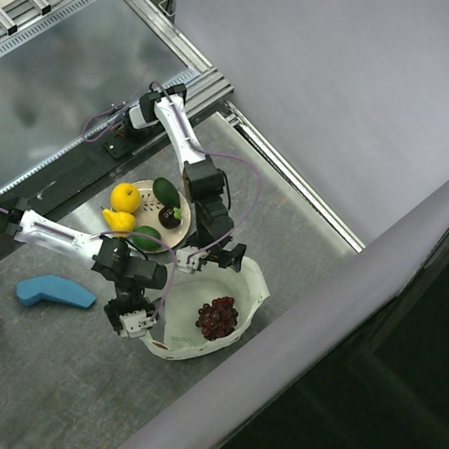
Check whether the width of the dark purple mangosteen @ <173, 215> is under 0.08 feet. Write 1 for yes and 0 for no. 0
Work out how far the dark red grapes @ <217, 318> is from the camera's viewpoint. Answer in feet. About 7.6 feet
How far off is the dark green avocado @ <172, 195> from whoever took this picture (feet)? About 8.3 feet
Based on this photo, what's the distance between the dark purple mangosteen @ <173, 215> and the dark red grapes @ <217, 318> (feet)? About 1.0 feet
